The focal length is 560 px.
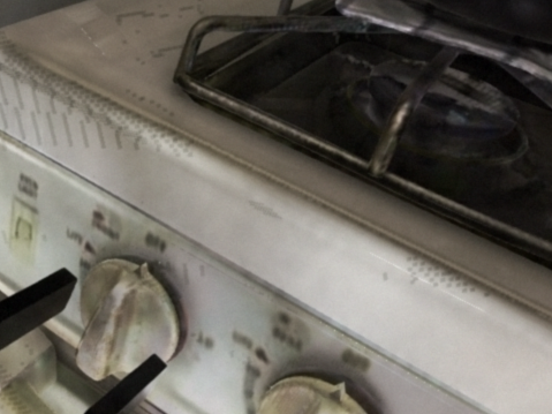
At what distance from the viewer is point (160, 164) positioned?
213mm

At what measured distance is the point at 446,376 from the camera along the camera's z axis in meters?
0.189

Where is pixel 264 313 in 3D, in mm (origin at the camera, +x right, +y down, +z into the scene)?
(-5, 40, 214)

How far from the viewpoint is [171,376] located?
0.808 ft

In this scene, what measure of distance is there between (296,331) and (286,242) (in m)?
0.035

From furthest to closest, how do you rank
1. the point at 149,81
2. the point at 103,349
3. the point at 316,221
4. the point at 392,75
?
the point at 392,75 > the point at 149,81 > the point at 103,349 > the point at 316,221

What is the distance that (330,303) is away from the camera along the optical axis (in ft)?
0.655

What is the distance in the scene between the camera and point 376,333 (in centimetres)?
19.5

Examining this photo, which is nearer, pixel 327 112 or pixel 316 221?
pixel 316 221

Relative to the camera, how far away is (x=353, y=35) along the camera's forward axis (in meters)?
0.411

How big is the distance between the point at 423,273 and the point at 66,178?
0.494 ft

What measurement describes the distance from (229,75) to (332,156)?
0.096m

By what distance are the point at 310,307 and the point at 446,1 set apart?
0.149 metres

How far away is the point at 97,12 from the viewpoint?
0.281m

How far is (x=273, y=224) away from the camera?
0.199 meters

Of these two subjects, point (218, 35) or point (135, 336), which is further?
point (218, 35)

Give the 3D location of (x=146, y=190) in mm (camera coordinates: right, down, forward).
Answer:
(-51, -6, 220)

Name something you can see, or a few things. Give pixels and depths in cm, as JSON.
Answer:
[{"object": "burner knob", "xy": [127, 324], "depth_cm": 21.9}, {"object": "grate", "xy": [386, 178], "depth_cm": 22.8}]
